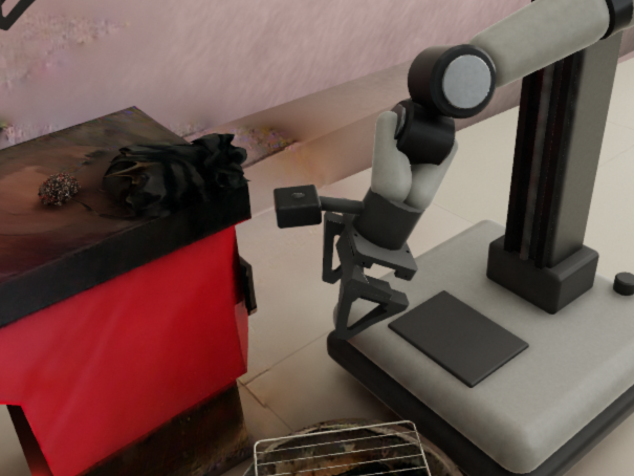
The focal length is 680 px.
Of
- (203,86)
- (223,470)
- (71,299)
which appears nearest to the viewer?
(71,299)

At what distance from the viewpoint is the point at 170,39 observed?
1913 millimetres

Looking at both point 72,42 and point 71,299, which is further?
point 72,42

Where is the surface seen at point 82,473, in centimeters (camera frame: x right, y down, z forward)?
(-36.1, 36.2, 104.9)

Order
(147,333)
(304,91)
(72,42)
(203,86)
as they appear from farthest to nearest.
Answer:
(304,91) > (203,86) > (72,42) > (147,333)

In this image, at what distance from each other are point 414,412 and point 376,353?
0.395ft

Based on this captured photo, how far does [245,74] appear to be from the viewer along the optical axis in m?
2.112

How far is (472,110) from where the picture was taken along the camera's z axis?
1.972ft

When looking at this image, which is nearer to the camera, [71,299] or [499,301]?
[71,299]

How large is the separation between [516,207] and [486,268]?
0.175 meters

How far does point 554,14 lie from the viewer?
1.974 ft

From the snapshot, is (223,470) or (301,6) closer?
(223,470)

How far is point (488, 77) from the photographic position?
1.945ft

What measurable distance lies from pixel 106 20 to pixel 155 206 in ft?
3.633

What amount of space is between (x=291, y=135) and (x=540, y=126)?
1.046m

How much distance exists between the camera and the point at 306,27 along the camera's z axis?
2.168 meters

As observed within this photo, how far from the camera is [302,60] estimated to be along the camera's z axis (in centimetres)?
221.4

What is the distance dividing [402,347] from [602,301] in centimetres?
38.8

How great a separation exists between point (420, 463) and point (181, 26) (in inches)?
53.60

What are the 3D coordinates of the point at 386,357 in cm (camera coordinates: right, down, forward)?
(12.3, 21.2, 122.6)

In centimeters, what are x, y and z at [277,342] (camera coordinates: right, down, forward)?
(-8.9, 23.3, 152.7)

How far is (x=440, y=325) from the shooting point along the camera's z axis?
1236 mm

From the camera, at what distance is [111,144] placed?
1075 millimetres
